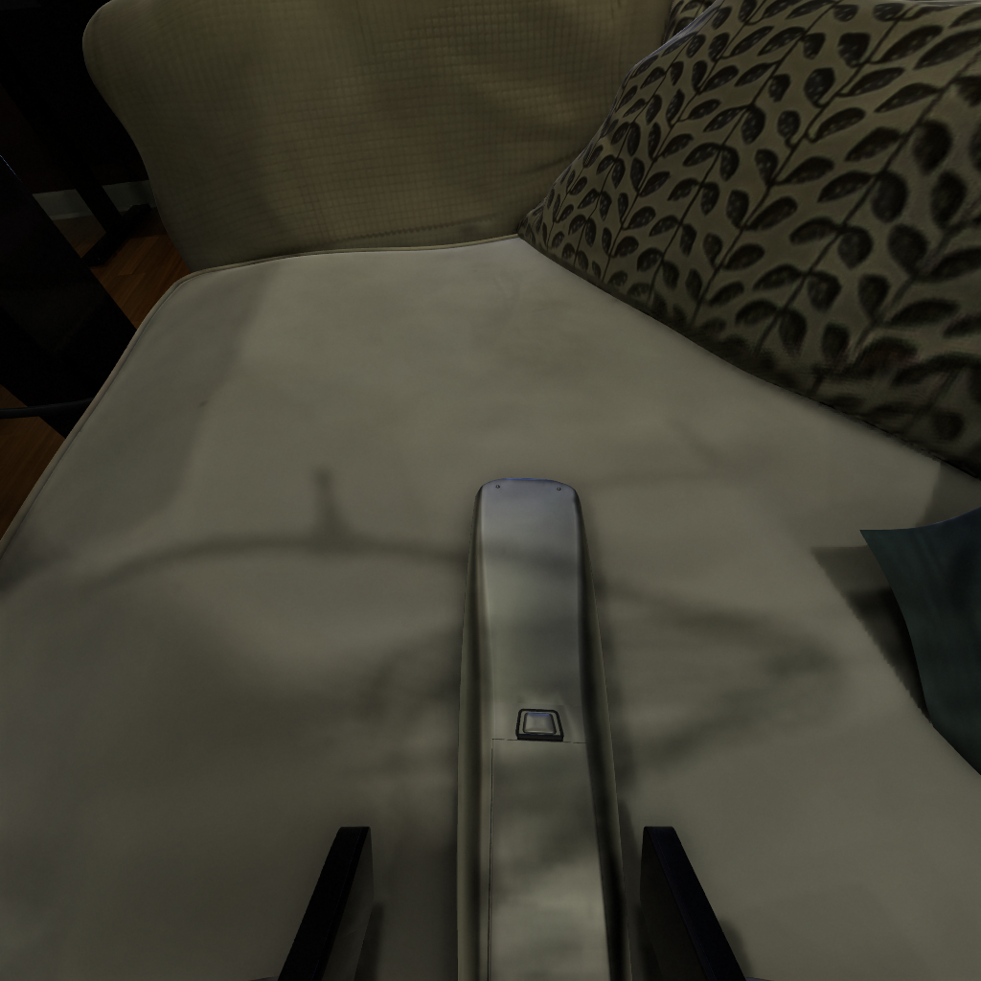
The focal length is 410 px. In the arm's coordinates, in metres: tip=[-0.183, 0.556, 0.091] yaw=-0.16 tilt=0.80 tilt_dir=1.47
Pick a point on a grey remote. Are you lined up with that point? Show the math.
Grey remote: pixel (555, 694)
Spot straight below the gripper: (505, 834)
Error right in the image ≈ 0.015 m
Error up in the image ≈ 0.031 m
Image right, in the arm's axes = (cos(yaw), sin(yaw)) = (cos(-0.16), sin(-0.16)) = (0.987, -0.159)
Image up, in the arm's axes = (-sin(yaw), cos(yaw)) = (0.159, 0.987)
Move = error right × image right + error up × image up = 0.015 × (0.987, -0.159) + 0.031 × (0.159, 0.987) = (0.020, 0.028) m
New position = tip + move = (-0.183, 0.556) + (0.020, 0.028) = (-0.163, 0.584) m
Length of the move = √(0.020² + 0.028²) = 0.034 m
Lined up (within 0.02 m)? 0.034 ≥ 0.02, so no
